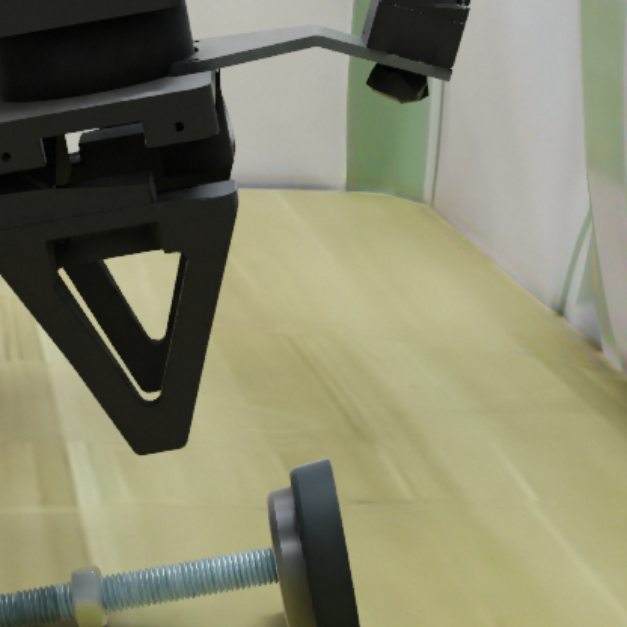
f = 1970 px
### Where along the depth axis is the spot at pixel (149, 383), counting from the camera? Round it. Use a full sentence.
The spot at pixel (149, 383) appears at a camera distance of 24 inches.

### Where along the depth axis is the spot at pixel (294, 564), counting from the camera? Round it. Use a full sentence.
The spot at pixel (294, 564) appears at a camera distance of 23 inches.

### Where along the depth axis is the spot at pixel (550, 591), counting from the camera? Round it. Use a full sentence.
The spot at pixel (550, 591) appears at a camera distance of 27 inches.

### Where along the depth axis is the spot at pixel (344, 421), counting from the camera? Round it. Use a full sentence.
The spot at pixel (344, 421) appears at a camera distance of 33 inches.

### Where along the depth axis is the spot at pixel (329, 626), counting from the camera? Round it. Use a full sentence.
The spot at pixel (329, 626) appears at a camera distance of 24 inches.

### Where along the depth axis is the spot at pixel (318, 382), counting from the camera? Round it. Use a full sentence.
The spot at pixel (318, 382) appears at a camera distance of 35 inches.

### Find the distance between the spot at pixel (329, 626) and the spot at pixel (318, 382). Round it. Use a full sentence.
A string stretched from the spot at pixel (329, 626) to the spot at pixel (318, 382) would measure 12 inches.

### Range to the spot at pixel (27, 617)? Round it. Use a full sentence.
From the lens, the spot at pixel (27, 617) is about 24 inches away.

